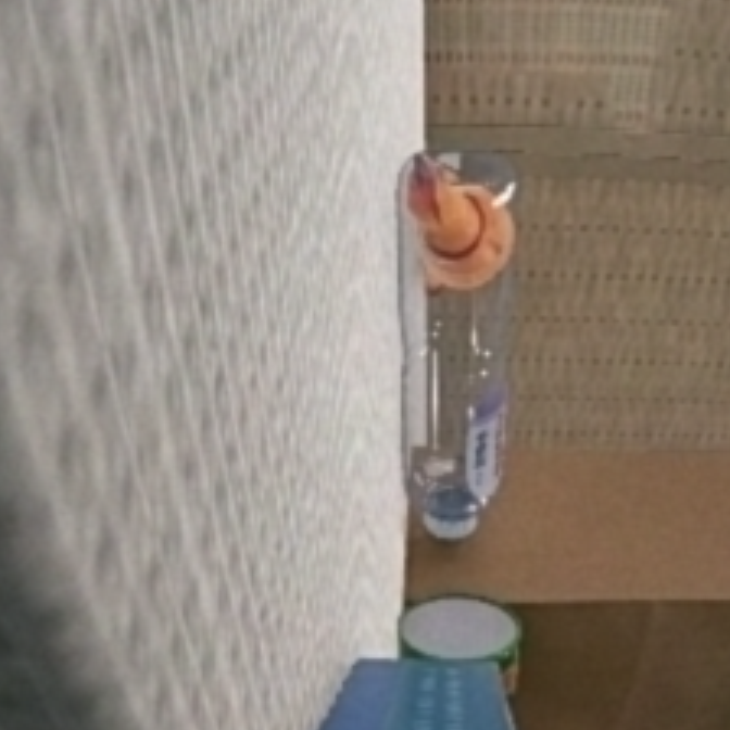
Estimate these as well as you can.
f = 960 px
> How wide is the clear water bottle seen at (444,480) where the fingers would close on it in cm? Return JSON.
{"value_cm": 5.2}
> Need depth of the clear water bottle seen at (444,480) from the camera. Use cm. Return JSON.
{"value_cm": 51.4}
